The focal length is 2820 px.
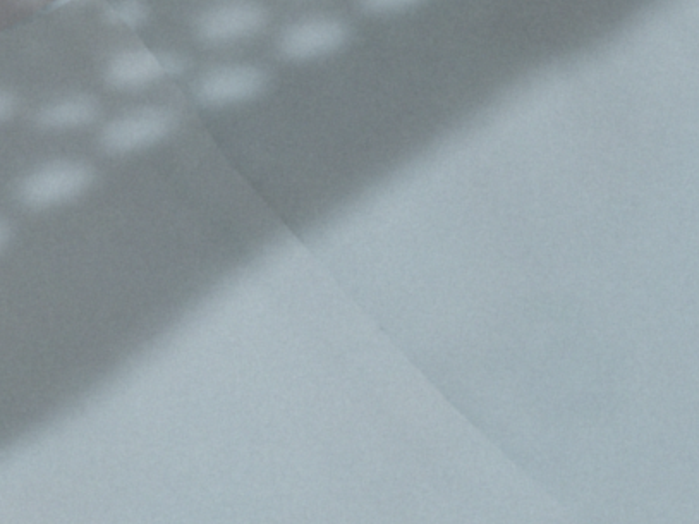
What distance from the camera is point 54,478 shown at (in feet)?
1.024

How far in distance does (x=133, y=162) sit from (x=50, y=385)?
0.100 feet

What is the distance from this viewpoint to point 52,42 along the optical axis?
0.346m

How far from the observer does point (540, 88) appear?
33.5 cm

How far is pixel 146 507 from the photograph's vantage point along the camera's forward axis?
0.309 m

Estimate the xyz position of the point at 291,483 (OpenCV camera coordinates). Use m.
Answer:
(-0.006, 0.024, 0.308)

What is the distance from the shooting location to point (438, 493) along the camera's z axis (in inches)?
11.99

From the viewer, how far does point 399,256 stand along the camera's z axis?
0.324 m

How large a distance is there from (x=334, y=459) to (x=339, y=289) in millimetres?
22

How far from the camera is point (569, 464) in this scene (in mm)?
305

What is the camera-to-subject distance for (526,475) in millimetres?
304

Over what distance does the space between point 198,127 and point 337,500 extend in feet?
0.178

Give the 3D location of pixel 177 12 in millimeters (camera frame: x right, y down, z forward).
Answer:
(-21, -31, 348)

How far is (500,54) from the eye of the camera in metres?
0.338

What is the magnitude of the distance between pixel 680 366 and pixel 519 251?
0.024 meters

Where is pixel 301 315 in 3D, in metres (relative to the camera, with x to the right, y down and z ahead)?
(-0.005, 0.006, 0.319)
